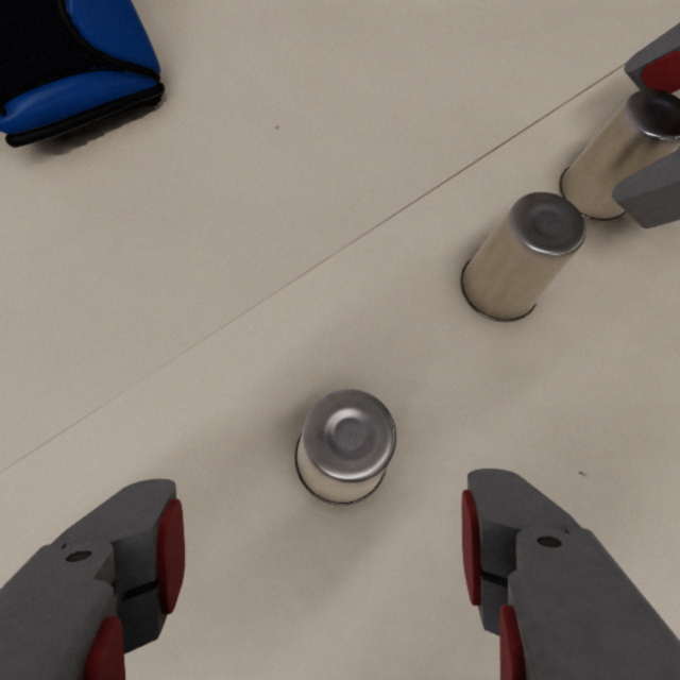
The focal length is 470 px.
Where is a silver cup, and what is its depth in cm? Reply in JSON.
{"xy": [337, 461], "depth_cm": 22.8}
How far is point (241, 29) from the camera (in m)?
0.449
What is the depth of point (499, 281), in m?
0.315
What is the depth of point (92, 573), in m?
0.115
